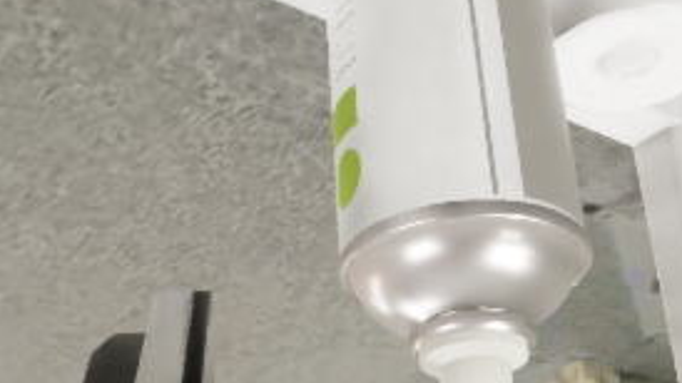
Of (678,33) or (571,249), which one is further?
(678,33)

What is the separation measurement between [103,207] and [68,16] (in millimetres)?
512

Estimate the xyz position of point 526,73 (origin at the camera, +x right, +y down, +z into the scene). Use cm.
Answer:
(4.8, -3.1, 31.4)

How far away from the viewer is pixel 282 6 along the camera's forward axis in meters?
1.51

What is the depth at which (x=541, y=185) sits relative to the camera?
29.8cm

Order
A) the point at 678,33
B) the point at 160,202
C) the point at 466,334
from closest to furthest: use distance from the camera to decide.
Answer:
1. the point at 466,334
2. the point at 678,33
3. the point at 160,202

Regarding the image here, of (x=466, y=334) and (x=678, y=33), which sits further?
(x=678, y=33)

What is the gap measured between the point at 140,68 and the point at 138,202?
38.2 centimetres

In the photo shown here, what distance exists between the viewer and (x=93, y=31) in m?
1.54

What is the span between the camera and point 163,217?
1992 millimetres

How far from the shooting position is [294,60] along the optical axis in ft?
5.30

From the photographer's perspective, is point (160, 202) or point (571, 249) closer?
point (571, 249)

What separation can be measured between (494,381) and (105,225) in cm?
176.6

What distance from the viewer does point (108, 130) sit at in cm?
174.7

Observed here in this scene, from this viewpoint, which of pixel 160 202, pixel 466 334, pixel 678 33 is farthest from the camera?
pixel 160 202

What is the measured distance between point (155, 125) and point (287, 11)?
328 millimetres

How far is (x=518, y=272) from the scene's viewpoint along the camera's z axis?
293mm

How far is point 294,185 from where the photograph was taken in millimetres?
1916

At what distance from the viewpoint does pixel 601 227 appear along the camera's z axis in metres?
2.10

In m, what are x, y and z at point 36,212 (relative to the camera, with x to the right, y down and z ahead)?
(-0.502, 0.035, 1.956)

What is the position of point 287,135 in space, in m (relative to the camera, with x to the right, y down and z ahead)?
(-0.080, -0.083, 1.783)

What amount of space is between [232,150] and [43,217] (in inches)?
14.99

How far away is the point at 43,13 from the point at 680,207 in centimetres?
116.5
